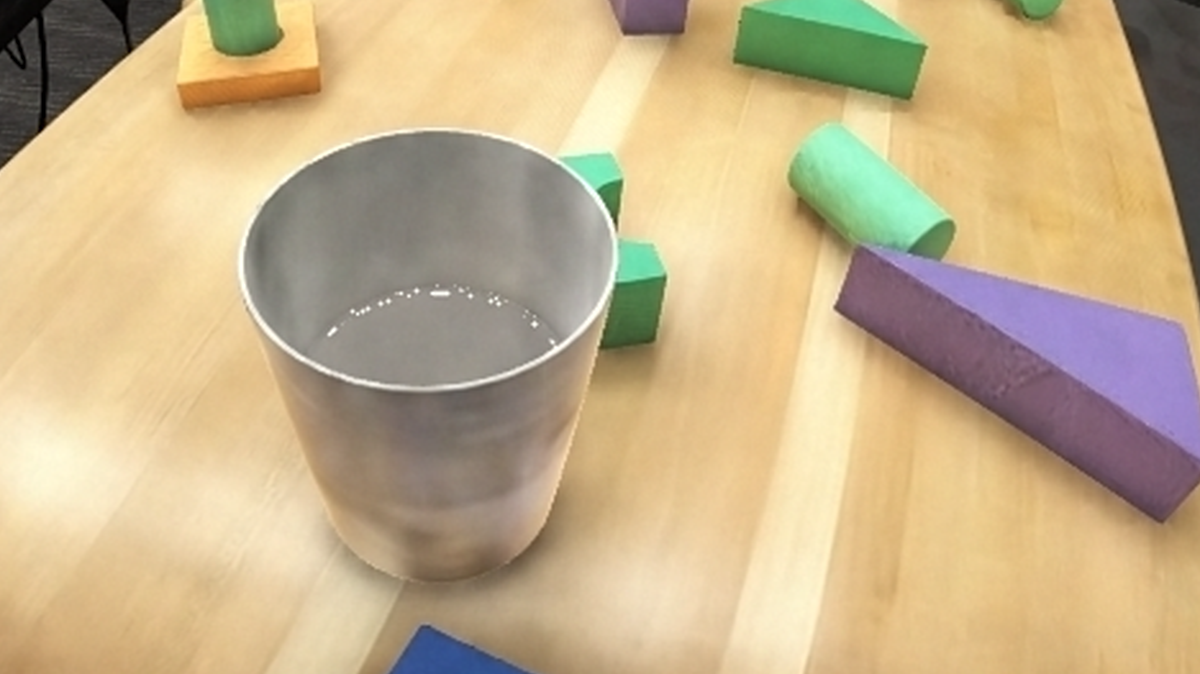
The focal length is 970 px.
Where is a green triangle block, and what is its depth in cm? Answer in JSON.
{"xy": [821, 47], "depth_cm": 50.1}
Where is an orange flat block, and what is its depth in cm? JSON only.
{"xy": [198, 83], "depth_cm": 48.3}
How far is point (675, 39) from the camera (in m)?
0.543
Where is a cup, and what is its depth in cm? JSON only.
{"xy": [450, 454], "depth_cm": 23.4}
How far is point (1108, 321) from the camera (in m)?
0.329
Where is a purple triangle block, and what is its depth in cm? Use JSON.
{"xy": [1060, 375], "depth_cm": 31.5}
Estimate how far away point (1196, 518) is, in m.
0.302
